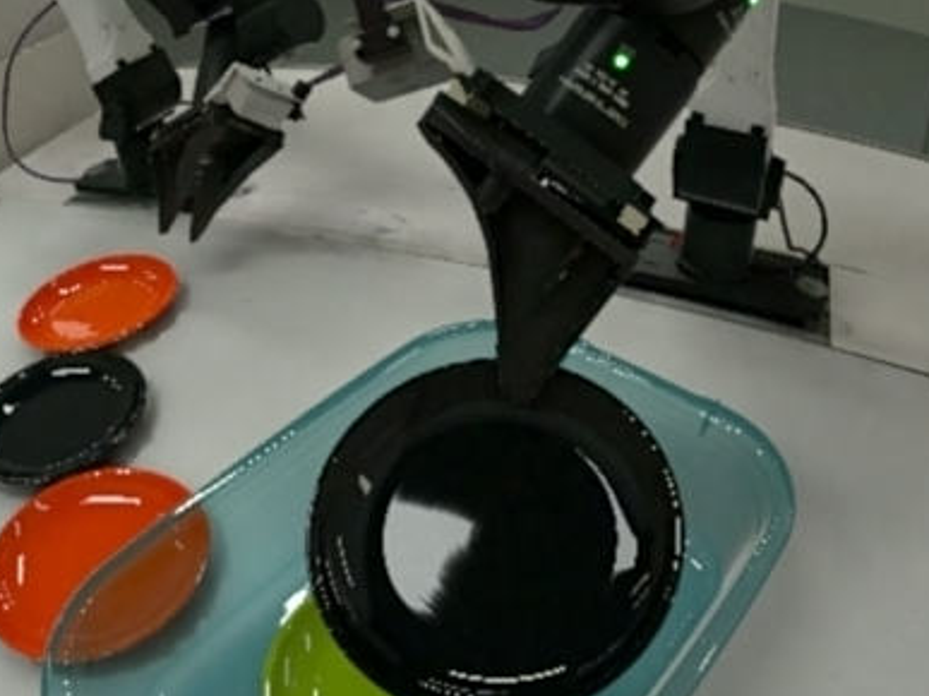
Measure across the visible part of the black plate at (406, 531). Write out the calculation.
Actual size ~ 15.0 cm
Edge pixels: (304, 541), (686, 541)
Size in pixels = 686 - 304 = 382 px
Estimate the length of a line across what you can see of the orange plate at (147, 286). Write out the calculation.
Actual size ~ 15.2 cm
Edge pixels: (16, 329), (177, 275)
Size in pixels = sqrt((177 - 16)**2 + (329 - 275)**2) = 170 px
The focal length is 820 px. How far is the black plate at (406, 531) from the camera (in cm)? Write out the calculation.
Distance from the camera = focal length * actual size / size in pixels = 820 * 15.0 / 382 = 32.2 cm
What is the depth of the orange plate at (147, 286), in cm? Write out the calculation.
Distance from the camera = focal length * actual size / size in pixels = 820 * 15.2 / 170 = 73.3 cm
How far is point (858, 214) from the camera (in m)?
0.717
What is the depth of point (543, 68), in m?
0.291
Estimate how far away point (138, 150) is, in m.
0.823
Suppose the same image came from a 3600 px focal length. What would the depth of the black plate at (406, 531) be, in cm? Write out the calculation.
Distance from the camera = focal length * actual size / size in pixels = 3600 * 15.0 / 382 = 141.4 cm
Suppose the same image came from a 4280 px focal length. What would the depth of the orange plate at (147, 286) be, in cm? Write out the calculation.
Distance from the camera = focal length * actual size / size in pixels = 4280 * 15.2 / 170 = 382.7 cm
